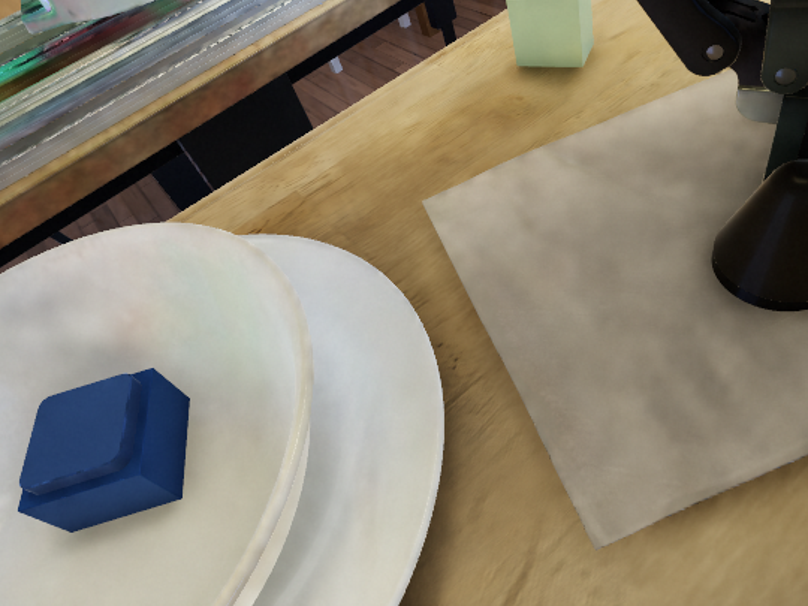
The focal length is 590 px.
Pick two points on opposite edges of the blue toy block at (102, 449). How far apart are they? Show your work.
Physical span ≈ 3.7 cm
Edges: (83, 386), (122, 516)
Span in the image = √((122 - 83)² + (516 - 386)²) = 136 px
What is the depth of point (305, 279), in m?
0.192
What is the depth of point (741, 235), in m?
0.160
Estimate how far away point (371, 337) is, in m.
0.169
